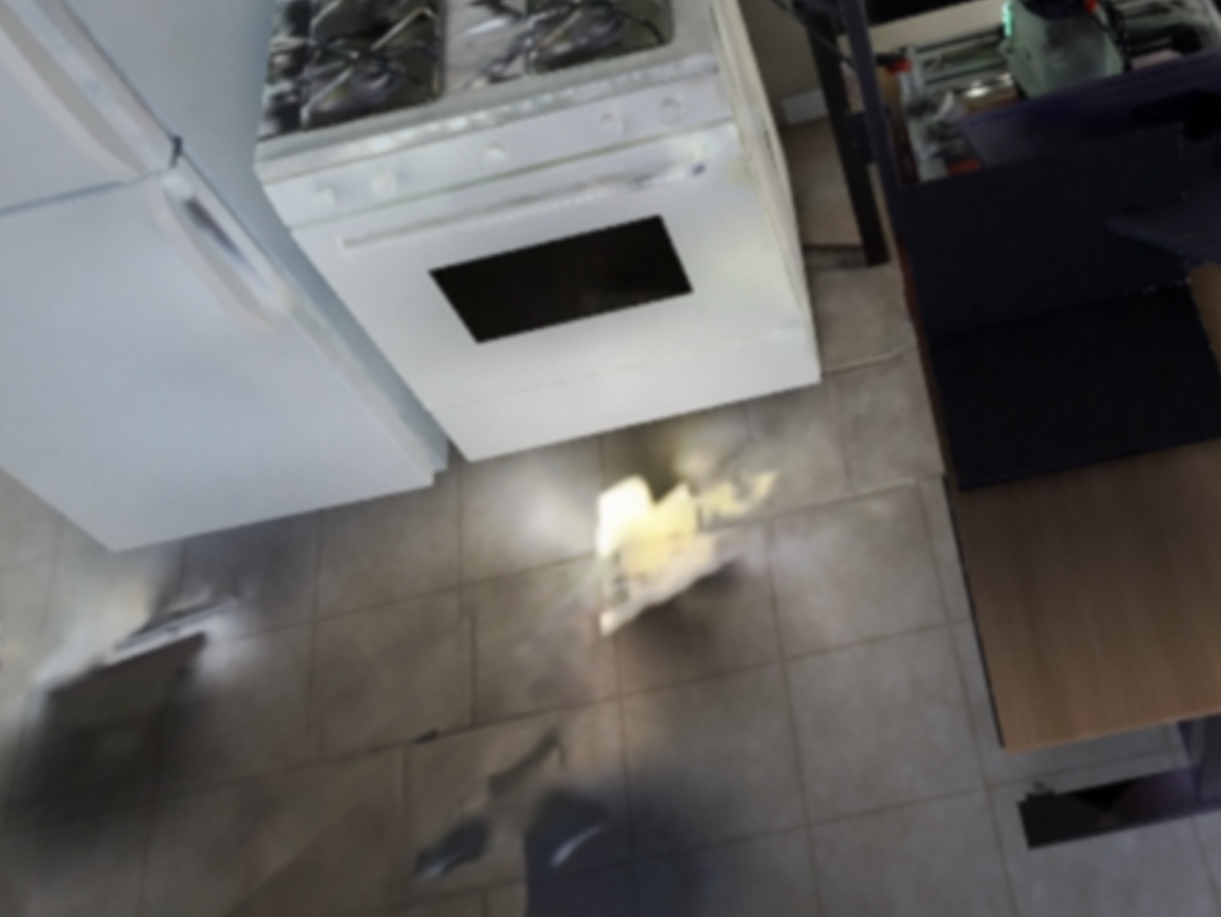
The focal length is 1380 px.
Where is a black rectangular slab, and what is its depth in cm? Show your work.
Pixel: (1031, 305)
Opposite edges: (1035, 155), (1100, 463)
Span in the image = √((1100 - 1035)² + (463 - 155)²) = 315 px
Real span ≈ 40.7 cm
Depth = focal length · real span / span in the image = 1380 · 40.7 / 315 = 178.3 cm
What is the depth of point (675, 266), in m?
2.459
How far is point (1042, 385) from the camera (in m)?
1.866
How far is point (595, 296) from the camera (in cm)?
249.8
